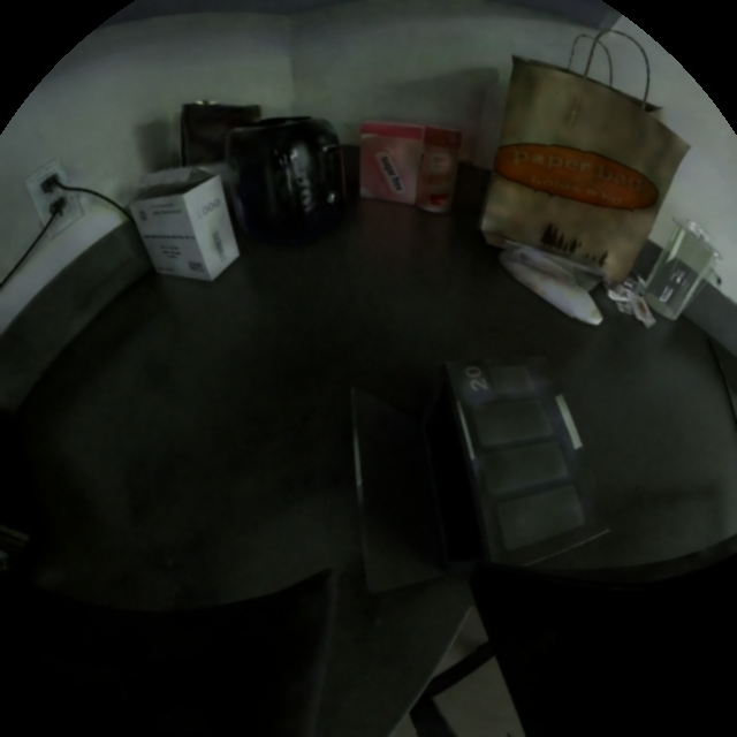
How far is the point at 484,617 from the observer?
6.1cm

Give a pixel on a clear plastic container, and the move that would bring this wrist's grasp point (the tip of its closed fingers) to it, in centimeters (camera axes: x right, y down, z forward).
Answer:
(678, 260), offset (52.4, -25.1, 21.6)

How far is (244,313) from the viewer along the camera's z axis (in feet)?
1.116

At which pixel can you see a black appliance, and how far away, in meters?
(299, 194), 0.371 meters

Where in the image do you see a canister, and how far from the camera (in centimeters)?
(442, 184), 47.6 centimeters

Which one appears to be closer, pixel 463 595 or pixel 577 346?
pixel 463 595

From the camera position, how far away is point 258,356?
0.300 metres

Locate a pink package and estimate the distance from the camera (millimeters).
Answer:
(399,144), 453 millimeters

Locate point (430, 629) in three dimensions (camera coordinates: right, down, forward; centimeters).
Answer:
(4.4, 18.5, 15.3)

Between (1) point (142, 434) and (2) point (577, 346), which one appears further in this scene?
(2) point (577, 346)

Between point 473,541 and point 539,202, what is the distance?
400 mm

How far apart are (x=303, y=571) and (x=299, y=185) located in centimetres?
44.6

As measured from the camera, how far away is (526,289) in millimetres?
382

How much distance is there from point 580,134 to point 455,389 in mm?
355

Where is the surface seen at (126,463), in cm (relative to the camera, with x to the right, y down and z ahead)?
(-23.8, 9.3, 21.8)

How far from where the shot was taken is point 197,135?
0.341 meters

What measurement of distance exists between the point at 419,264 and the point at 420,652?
0.438m

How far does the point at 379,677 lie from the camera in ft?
0.425

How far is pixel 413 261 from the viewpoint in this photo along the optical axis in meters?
0.409

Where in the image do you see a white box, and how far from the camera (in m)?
[188,225], 0.310 m

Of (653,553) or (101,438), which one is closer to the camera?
(653,553)

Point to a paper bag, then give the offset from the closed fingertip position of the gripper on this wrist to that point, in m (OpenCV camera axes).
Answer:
(602, 192), offset (0.293, -0.293, 0.181)

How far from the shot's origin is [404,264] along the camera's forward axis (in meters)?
0.404
